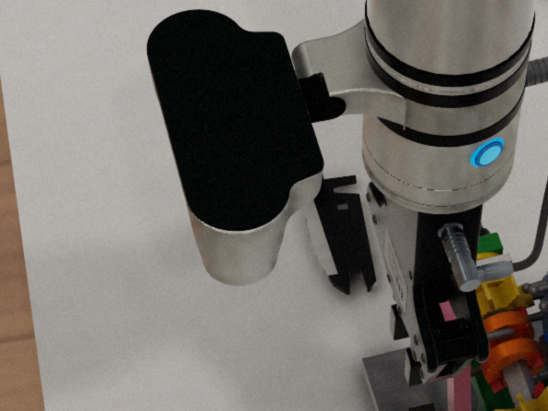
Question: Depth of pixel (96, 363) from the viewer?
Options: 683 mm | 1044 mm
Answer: 1044 mm

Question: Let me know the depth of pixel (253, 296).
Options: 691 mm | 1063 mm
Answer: 1063 mm

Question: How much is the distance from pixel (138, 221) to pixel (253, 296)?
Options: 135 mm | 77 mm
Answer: 77 mm

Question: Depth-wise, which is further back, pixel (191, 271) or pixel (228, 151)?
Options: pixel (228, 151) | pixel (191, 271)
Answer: pixel (191, 271)

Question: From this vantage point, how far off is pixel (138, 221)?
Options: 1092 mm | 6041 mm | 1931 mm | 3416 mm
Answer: 1092 mm

